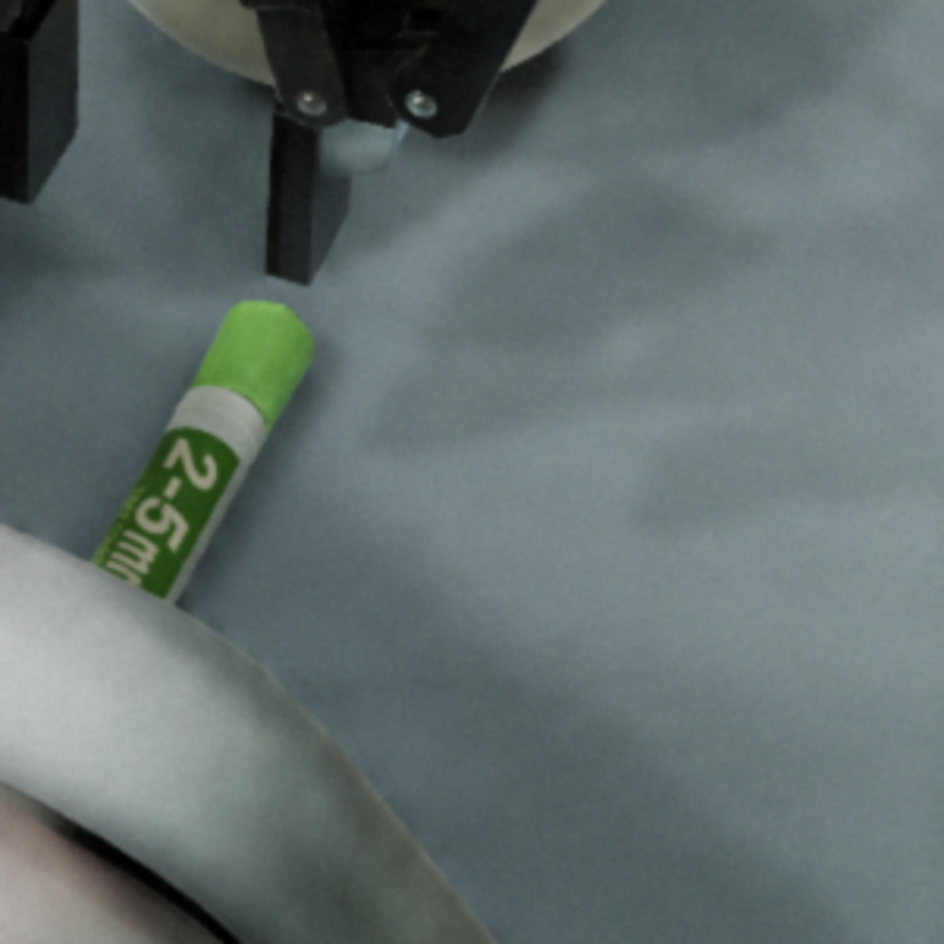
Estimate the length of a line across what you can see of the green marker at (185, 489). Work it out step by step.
Actual size ≈ 1.7 cm
Opposite edges: (144, 466), (225, 511)
Size in pixels = √((225 - 144)² + (511 - 466)²) = 93 px
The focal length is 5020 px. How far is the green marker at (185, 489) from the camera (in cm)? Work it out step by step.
Distance from the camera = focal length · actual size / size in pixels = 5020 · 1.7 / 93 = 91.8 cm
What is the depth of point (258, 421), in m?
0.908
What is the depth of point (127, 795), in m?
0.500
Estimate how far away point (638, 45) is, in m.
0.986
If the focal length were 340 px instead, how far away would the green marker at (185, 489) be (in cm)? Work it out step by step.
Distance from the camera = focal length · actual size / size in pixels = 340 · 1.7 / 93 = 6.2 cm
